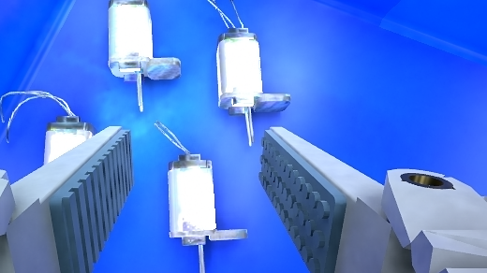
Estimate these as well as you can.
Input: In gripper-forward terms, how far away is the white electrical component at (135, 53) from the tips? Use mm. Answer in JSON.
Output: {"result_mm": 91}
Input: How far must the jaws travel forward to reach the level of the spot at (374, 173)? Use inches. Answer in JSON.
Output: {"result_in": 3.1}
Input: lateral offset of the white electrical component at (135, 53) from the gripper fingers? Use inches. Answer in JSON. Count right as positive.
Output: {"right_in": -1.3}
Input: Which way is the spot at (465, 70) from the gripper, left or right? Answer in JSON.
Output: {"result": "right"}
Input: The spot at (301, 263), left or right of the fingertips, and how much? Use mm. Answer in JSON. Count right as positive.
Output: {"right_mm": 61}
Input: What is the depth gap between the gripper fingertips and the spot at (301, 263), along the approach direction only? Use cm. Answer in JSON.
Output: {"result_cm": 5.0}
